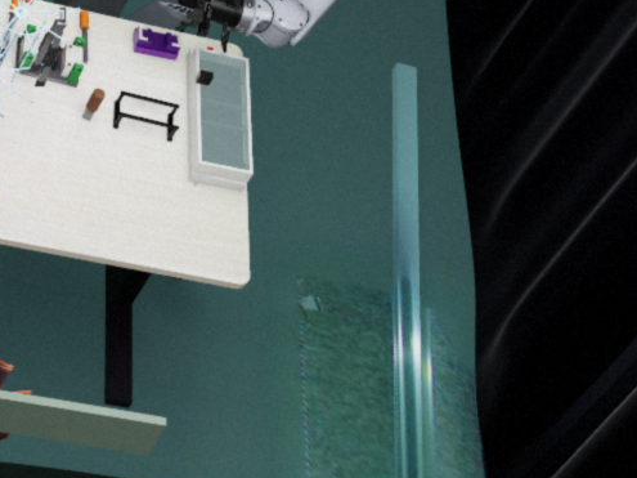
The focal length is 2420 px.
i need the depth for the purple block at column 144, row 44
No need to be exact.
5.0 m.
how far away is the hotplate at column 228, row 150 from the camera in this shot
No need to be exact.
4.8 m.
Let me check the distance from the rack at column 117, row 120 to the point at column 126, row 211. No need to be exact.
0.2 m.
